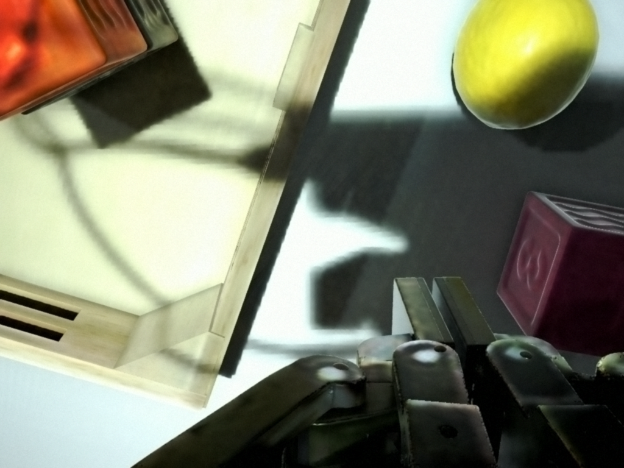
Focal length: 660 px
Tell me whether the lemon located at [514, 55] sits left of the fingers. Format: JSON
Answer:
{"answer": false}
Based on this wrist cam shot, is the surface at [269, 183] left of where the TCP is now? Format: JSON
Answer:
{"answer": true}
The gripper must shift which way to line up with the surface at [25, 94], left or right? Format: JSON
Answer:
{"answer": "left"}
